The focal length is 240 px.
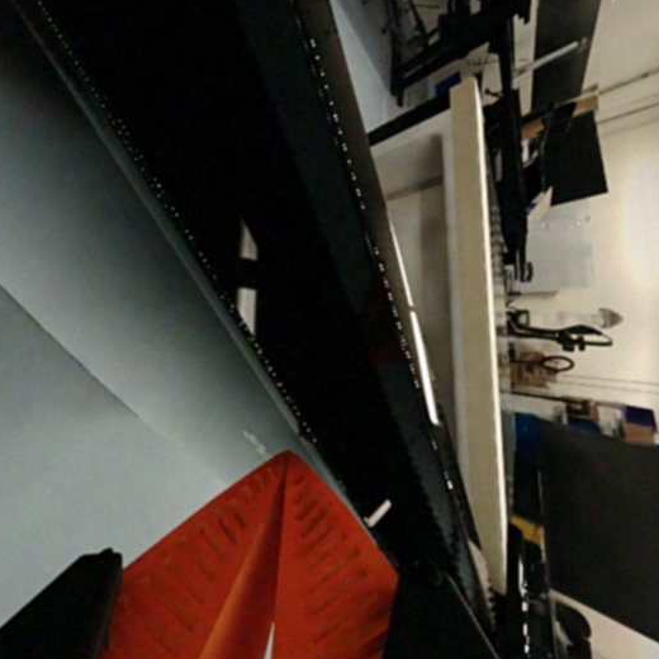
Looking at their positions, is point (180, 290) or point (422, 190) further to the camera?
point (422, 190)

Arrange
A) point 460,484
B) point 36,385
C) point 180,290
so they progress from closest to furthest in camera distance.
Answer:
point 180,290, point 460,484, point 36,385

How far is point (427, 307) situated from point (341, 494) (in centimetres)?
27.3

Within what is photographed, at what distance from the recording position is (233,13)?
29mm

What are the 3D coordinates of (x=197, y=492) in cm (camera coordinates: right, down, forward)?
(-42.6, 50.0, 86.7)

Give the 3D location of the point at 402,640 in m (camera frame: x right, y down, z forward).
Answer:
(0.008, 0.031, 0.030)

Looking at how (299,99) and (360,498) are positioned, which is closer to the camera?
(299,99)

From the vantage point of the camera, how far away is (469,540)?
0.350 feet

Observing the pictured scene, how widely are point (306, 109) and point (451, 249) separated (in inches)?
8.69

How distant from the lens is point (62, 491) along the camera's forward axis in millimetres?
615

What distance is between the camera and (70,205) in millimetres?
57

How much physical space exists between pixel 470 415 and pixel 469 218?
0.555 ft

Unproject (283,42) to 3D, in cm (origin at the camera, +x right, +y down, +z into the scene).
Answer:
(-0.6, -4.0, 2.8)

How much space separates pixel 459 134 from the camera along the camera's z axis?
201mm

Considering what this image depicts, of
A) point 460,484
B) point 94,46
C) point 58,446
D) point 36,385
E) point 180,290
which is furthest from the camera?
point 58,446

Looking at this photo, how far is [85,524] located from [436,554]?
895 millimetres

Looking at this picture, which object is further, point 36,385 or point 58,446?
point 58,446

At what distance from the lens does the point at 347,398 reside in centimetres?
8.1

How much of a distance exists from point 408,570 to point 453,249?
232 millimetres

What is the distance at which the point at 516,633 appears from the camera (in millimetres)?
201

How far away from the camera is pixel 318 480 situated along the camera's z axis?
6.2 cm

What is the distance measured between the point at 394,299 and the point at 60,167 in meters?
0.077

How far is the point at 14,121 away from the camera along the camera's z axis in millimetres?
45
